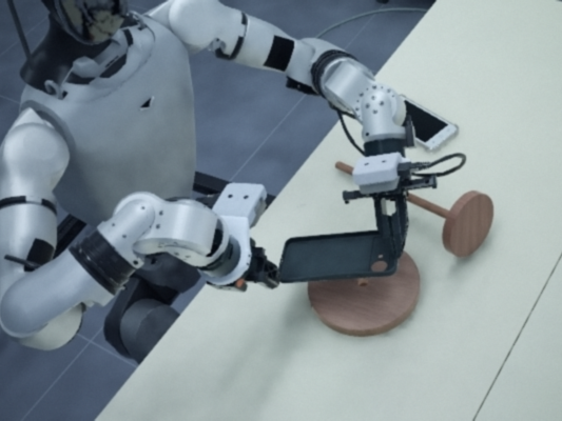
Query: distance from the surface at (288, 281) to the black phone case at (355, 255)? Round it.
Result: It's about 9cm.
Query: distance from the surface at (541, 61) to the wooden stand at (473, 229)? Round it.
Result: It's about 40cm.
Query: distance from the surface at (304, 195) to the surface at (124, 236)? Round it.
Result: It's about 42cm.
Query: distance from the surface at (240, 387) to the surface at (298, 296)? Round it.
Result: It's about 15cm.
Query: Give me the depth of the wooden stand at (473, 229). Round it.
Result: The camera is 102cm from the wooden stand at (473, 229).
